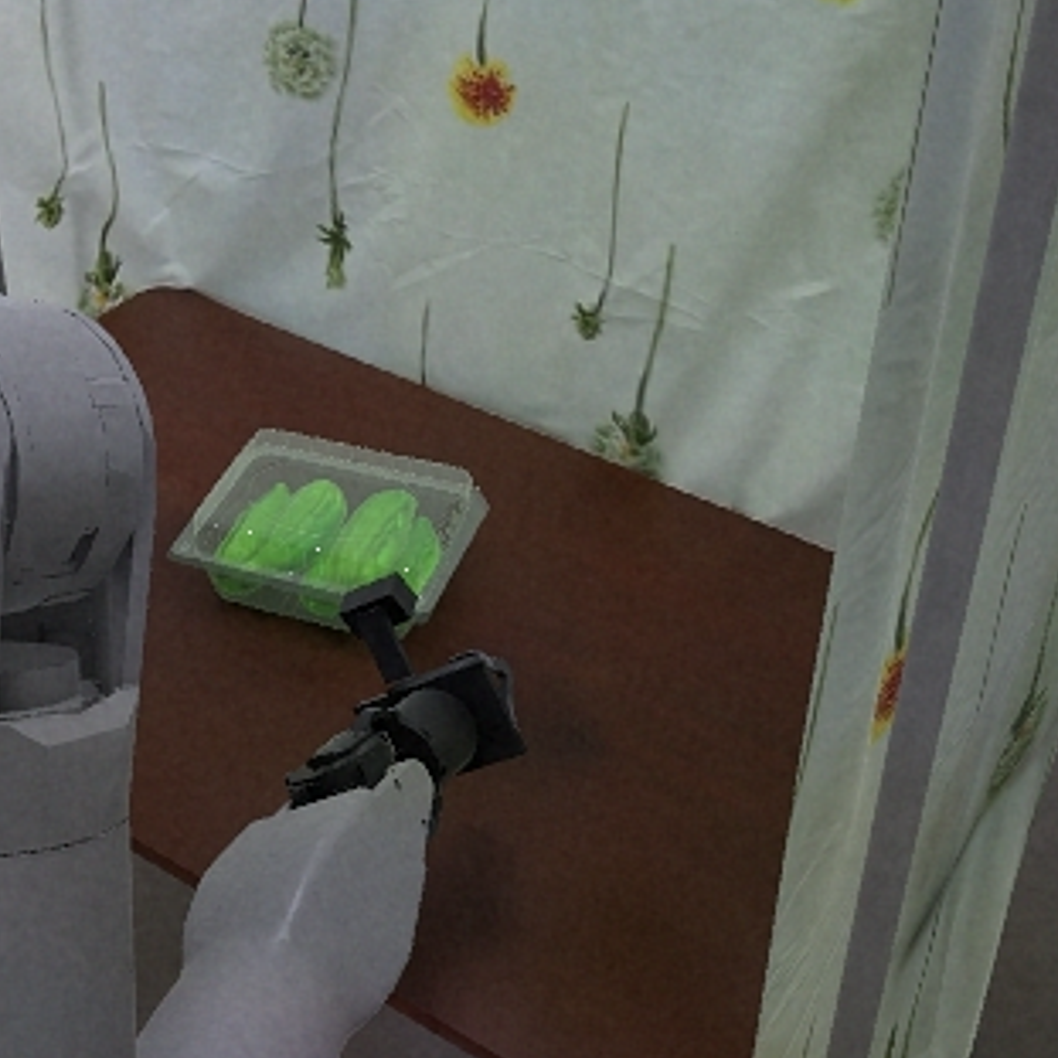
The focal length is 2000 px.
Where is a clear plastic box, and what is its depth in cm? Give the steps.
Location: (358, 518)
Endpoints: (204, 500), (458, 563)
Size in the image = √((458 - 204)² + (563 - 500)²) = 262 px
True size ≈ 21.2 cm
Depth = focal length × true size / size in the image = 2000 × 21.2 / 262 = 161.8 cm
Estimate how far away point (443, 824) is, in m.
1.460
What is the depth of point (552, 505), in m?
1.759
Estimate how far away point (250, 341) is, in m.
1.985
